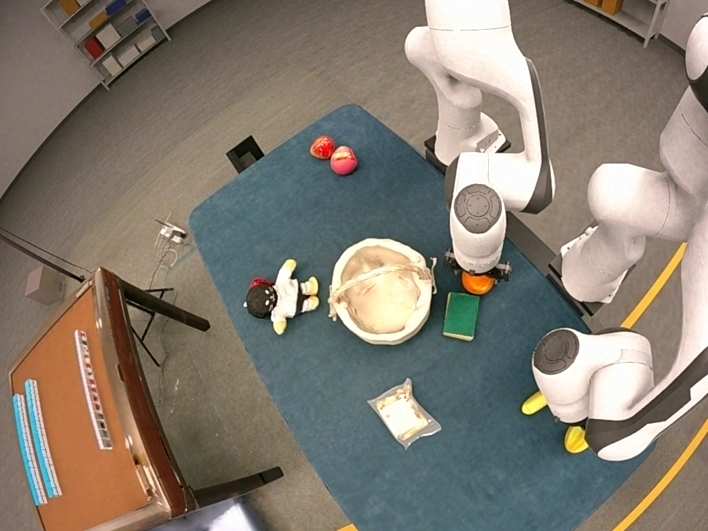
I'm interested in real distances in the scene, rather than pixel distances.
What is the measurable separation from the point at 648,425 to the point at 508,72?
44.6 centimetres

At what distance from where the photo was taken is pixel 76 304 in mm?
1066

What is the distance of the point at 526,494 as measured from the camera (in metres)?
0.567

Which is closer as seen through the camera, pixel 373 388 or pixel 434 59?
pixel 434 59

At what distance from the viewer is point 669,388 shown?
0.707 feet

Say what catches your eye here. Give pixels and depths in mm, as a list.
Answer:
- pink peach (340, 158): 932 mm
- bread bag (411, 424): 651 mm
- white lined basket (394, 311): 775 mm

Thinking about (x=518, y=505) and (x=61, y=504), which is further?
(x=61, y=504)

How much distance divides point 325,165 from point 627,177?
824 millimetres

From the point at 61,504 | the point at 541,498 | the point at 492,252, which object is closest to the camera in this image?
the point at 492,252

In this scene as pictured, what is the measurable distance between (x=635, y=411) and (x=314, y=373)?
66.5 cm

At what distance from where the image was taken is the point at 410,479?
64.2 cm

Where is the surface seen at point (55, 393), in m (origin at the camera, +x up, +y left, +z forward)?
(-0.511, 1.196, 0.932)

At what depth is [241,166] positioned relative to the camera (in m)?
1.682

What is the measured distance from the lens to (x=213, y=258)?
0.979 m

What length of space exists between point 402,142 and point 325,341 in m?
0.629

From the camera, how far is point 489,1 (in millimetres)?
289

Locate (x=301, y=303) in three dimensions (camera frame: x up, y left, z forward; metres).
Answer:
(-0.094, 0.130, 0.832)

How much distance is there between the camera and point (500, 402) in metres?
0.665
